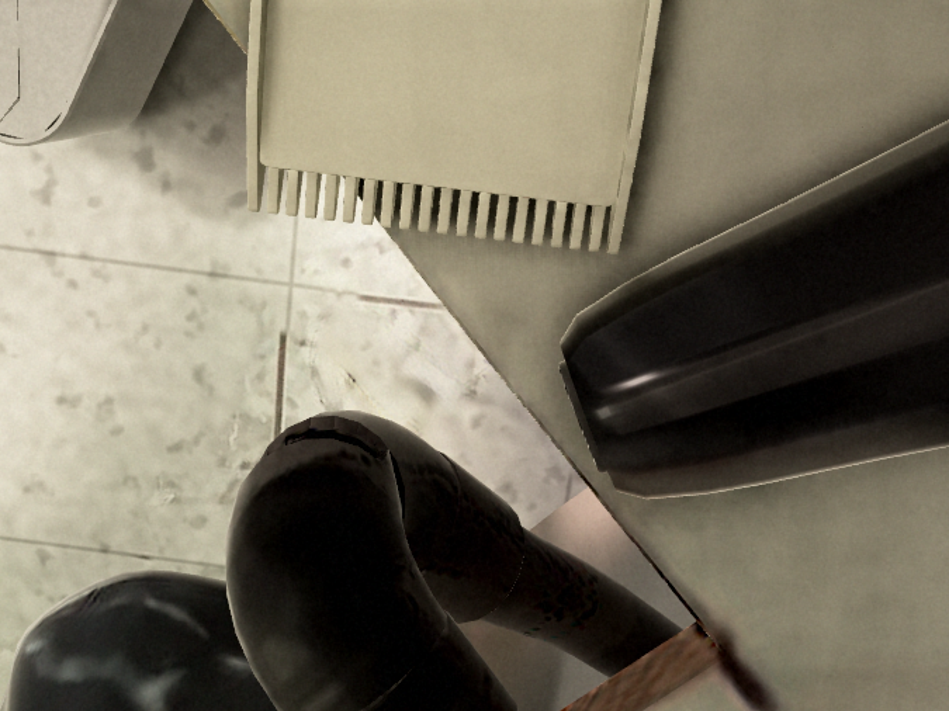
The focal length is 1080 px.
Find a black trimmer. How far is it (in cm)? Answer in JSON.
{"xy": [764, 381], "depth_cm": 11.8}
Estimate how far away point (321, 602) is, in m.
0.18
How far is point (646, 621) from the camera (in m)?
0.33
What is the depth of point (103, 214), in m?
1.15
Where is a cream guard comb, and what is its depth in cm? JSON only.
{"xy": [541, 65], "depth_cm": 13.1}
